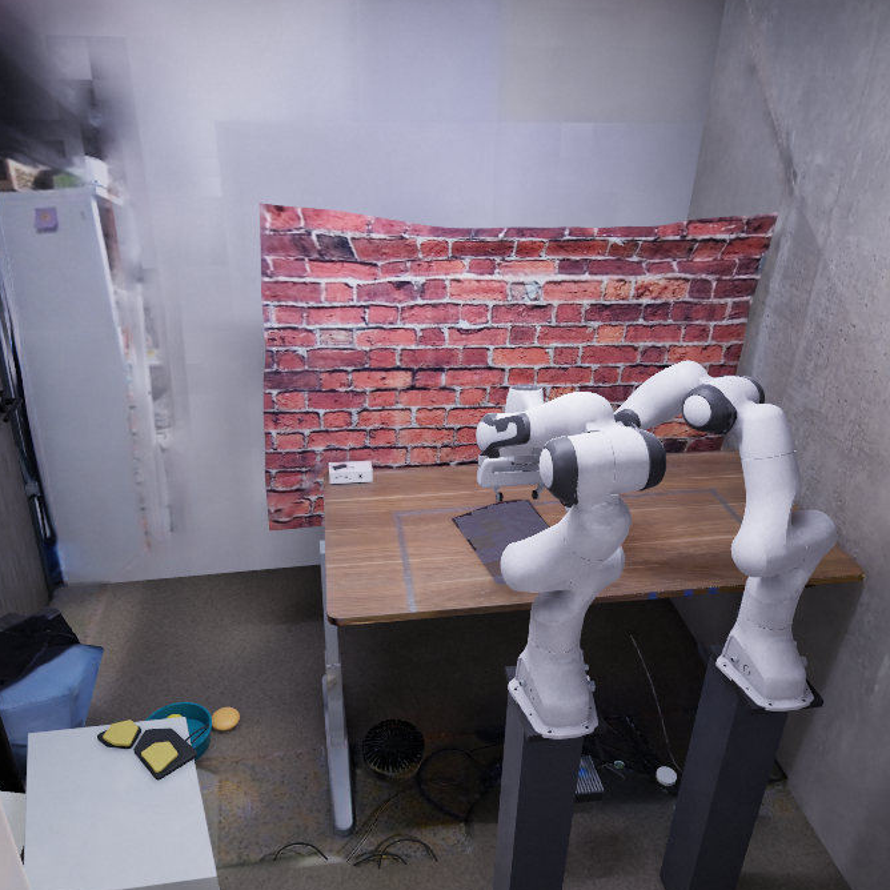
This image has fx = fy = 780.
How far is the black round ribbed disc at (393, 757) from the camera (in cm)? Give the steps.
Real span ≈ 21.3 cm
Endpoints: (393, 719), (393, 783)
Span in the image = 783 - 719 = 64 px
Depth = focal length × real span / span in the image = 780 × 21.3 / 64 = 259.6 cm
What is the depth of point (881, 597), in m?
2.113
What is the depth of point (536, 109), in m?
2.934
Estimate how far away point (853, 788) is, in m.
2.240
